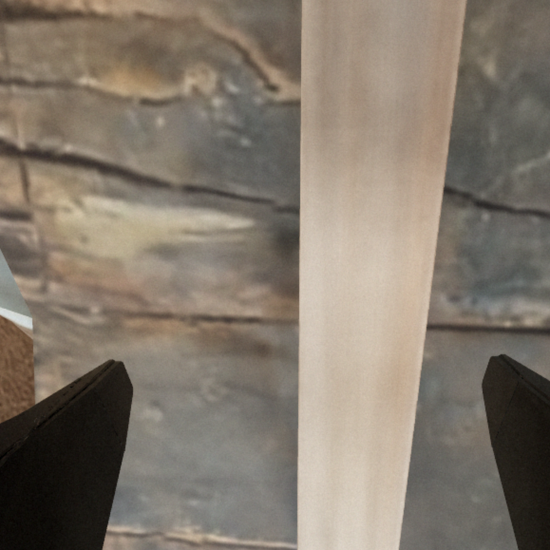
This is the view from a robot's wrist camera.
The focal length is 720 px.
> Tell me the distance from the viewpoint to point (307, 64).
a. 7 cm
b. 13 cm
c. 44 cm
d. 24 cm
b. 13 cm
> At what distance from the camera does the long light brown wooden plank at pixel (355, 223) appear?
a. 8 cm
b. 5 cm
c. 15 cm
c. 15 cm
> camera to point (71, 418) distance pls
a. 12 cm
b. 22 cm
c. 41 cm
a. 12 cm
> From the camera's point of view, which is nearer: point (514, 498) or point (372, 270)?
a. point (372, 270)
b. point (514, 498)
b. point (514, 498)
> Point (365, 173) is how far from the camera?
a. 14 cm
b. 62 cm
c. 7 cm
d. 30 cm
a. 14 cm
> The long light brown wooden plank at pixel (355, 223) is how far from point (510, 375)?
a. 2 cm
b. 1 cm
c. 4 cm
c. 4 cm
> What's the distance from my viewpoint to point (73, 483)?
a. 12 cm
b. 8 cm
c. 5 cm
d. 3 cm
a. 12 cm
